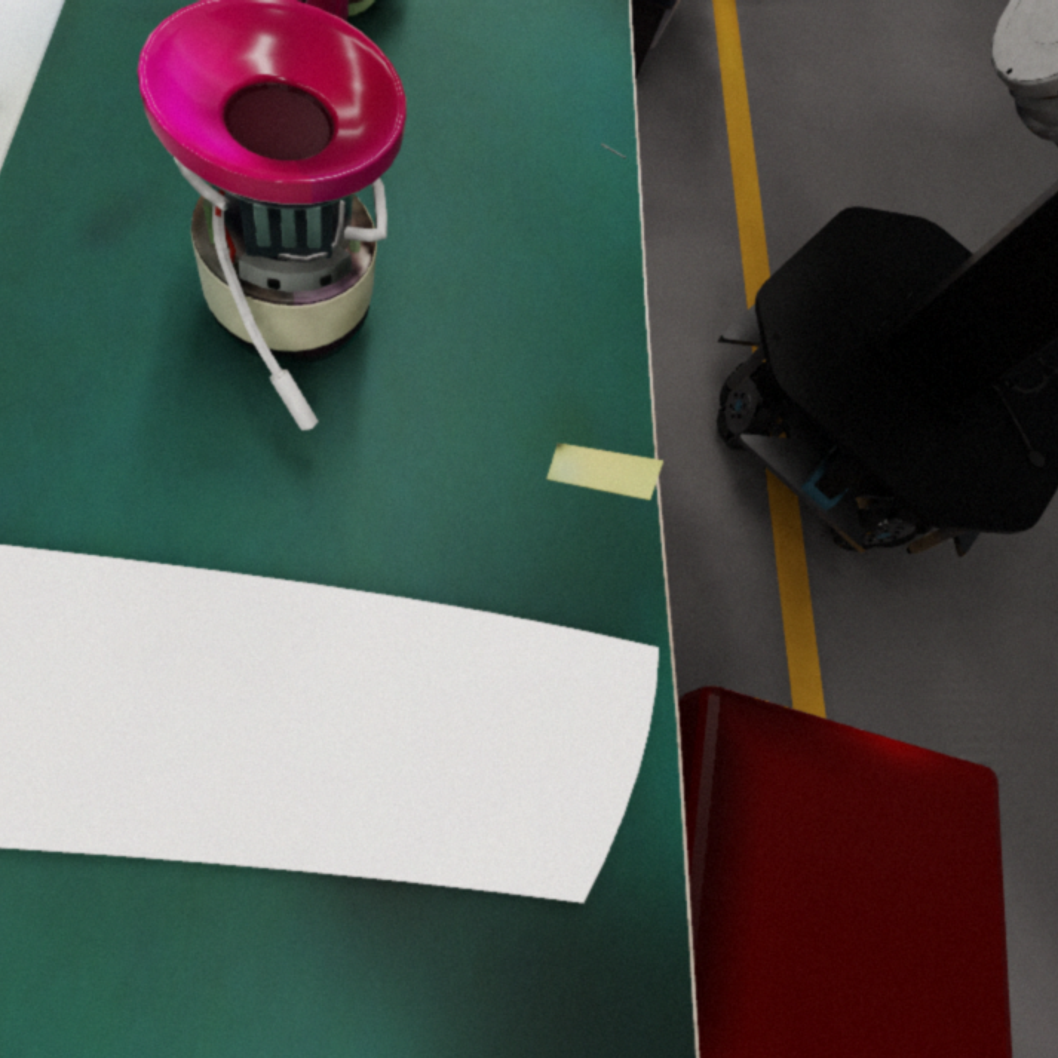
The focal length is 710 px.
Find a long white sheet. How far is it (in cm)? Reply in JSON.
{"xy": [383, 710], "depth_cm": 24.7}
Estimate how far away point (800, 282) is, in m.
1.069
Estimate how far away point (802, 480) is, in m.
1.095
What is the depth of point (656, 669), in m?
0.274
